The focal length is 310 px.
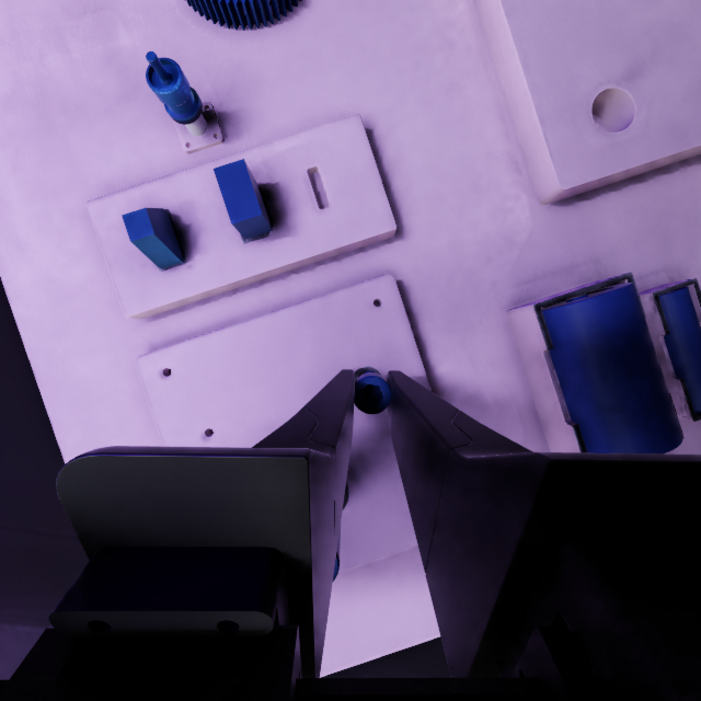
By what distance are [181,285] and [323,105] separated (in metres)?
0.098

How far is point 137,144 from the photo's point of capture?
134 millimetres

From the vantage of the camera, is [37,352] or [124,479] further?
[37,352]

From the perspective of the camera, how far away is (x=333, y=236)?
12.7 centimetres

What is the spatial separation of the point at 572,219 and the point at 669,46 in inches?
2.75

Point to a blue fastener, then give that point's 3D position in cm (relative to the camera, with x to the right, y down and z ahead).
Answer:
(367, 395), at (0.6, 1.5, 10.4)

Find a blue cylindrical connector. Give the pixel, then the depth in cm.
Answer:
(176, 91), 10.9 cm

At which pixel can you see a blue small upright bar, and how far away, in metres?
(159, 231), 0.114 metres

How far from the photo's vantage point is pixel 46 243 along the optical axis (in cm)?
13.4

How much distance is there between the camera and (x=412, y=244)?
13.6cm

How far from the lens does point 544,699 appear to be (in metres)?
0.036

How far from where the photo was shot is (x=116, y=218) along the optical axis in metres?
0.125

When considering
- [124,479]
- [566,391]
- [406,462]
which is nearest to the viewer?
[124,479]

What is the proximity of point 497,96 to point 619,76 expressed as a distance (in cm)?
4.4

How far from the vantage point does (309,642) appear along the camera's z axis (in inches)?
1.94

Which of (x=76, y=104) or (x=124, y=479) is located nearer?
(x=124, y=479)

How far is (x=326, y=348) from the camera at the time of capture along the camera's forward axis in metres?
0.127

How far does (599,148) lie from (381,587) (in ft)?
0.667

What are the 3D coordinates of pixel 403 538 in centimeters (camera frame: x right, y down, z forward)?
(2.2, 7.7, 12.8)

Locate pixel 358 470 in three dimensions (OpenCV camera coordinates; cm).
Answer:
(0.3, 4.9, 12.8)
